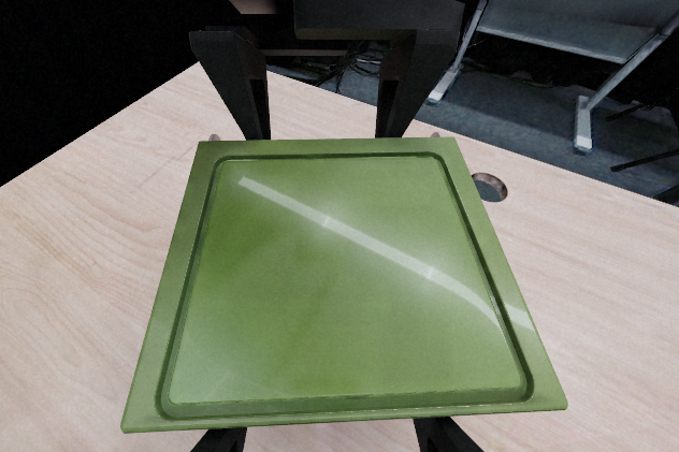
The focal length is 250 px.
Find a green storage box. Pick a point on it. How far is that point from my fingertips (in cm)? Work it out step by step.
Where the fingertips would meet: pixel (329, 401), depth ≈ 10.5 cm
Green storage box: pixel (350, 264), depth ≈ 10.0 cm
Ahead = object depth - fingertip depth = 10.0 - 10.5 = -0.5 cm
Right of the fingertips ≈ 0.8 cm
Down from the fingertips ≈ -5.8 cm
Total distance = sqrt(ahead^2 + right^2 + down^2) = sqrt((-0.5)^2 + 0.8^2 + (-5.8)^2) = 5.9 cm
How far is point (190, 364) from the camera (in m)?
0.082
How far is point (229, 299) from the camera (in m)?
0.092
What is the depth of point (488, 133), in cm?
131.1
